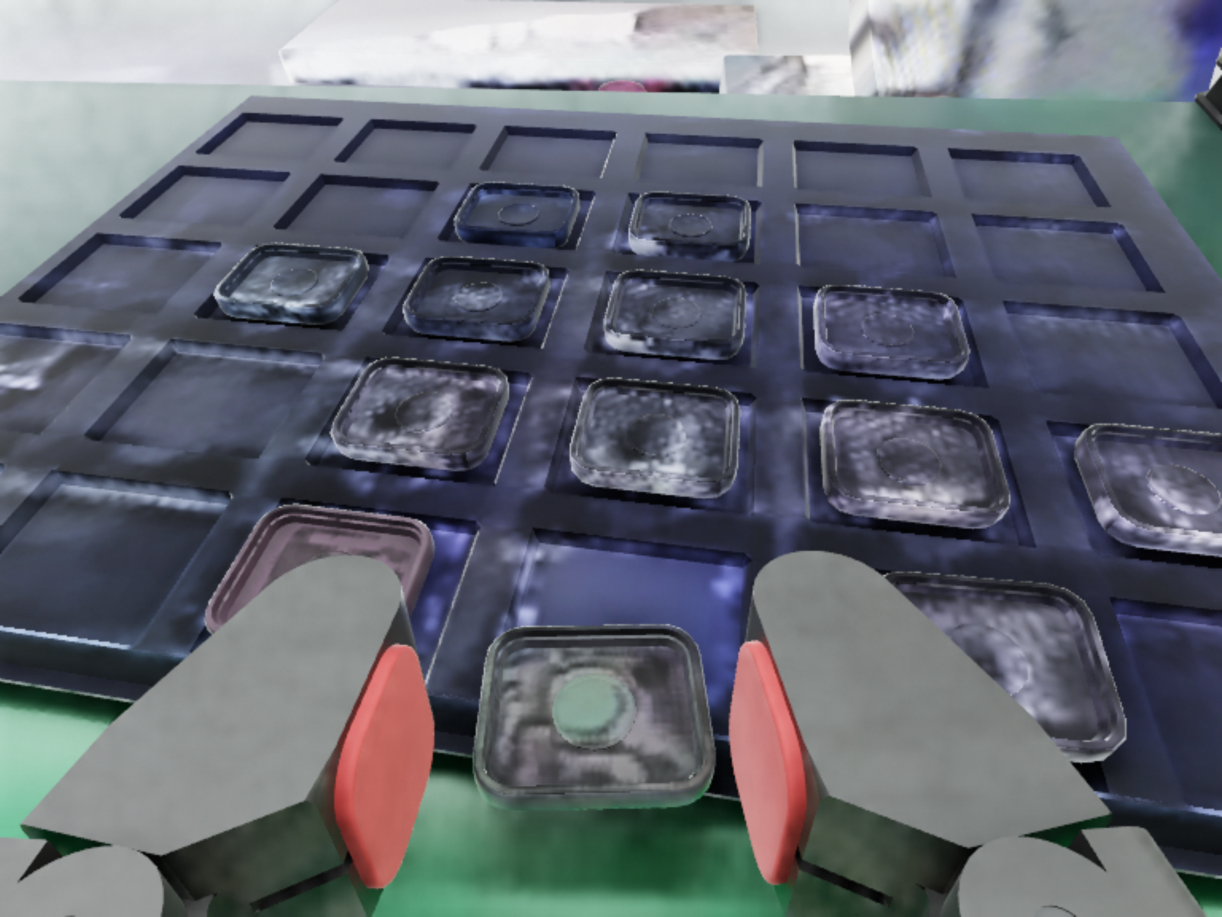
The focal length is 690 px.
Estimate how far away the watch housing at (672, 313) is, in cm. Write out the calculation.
True size ≈ 4.7 cm
Endpoints: (608, 308), (744, 320)
Size in the image = √((744 − 608)² + (320 − 308)²) = 137 px
Distance from the camera = focal length × true size / size in the image = 690 × 4.7 / 137 = 23.7 cm
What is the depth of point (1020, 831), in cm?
8.5
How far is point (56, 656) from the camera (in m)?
0.17
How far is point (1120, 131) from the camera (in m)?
0.38
